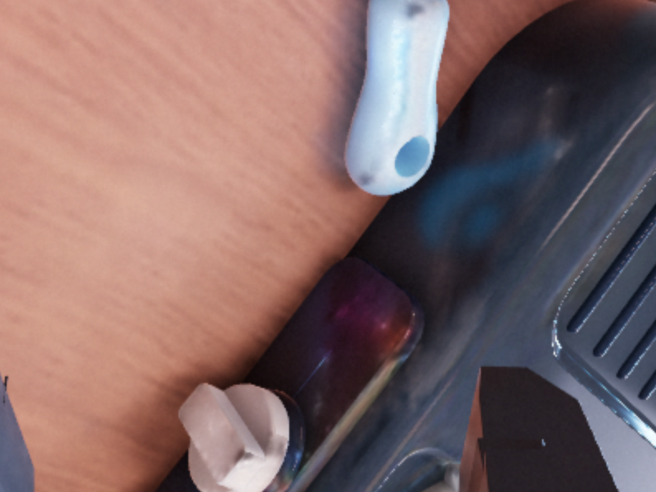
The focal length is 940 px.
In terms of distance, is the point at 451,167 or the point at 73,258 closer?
the point at 73,258

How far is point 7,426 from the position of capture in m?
0.108

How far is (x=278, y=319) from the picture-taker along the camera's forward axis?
234mm

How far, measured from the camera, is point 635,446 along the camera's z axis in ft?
0.869

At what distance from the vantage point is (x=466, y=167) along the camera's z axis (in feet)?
0.732

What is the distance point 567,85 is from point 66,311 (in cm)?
12.3

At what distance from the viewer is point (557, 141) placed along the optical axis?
0.210 meters

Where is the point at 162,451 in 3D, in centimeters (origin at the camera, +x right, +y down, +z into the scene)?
(-4.0, 5.0, 23.2)

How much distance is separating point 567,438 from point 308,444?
118 millimetres

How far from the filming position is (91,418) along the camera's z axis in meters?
0.216

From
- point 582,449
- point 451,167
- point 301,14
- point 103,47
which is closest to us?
point 582,449

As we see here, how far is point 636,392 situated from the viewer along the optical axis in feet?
0.856

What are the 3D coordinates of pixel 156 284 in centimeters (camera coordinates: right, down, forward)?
(-3.8, 0.9, 21.0)

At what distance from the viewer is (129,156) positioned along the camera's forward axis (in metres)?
0.194

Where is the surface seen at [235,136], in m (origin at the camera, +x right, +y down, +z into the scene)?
(-0.020, -0.024, 0.205)

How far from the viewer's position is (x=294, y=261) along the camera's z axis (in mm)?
229

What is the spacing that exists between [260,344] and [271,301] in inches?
0.47

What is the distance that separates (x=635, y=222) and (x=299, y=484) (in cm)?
10.2

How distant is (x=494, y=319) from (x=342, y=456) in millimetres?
45

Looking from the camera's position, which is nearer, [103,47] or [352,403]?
[103,47]

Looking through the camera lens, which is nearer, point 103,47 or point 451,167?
point 103,47

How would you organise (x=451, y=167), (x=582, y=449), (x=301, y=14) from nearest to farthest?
(x=582, y=449), (x=301, y=14), (x=451, y=167)

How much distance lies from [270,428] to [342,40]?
3.43 inches
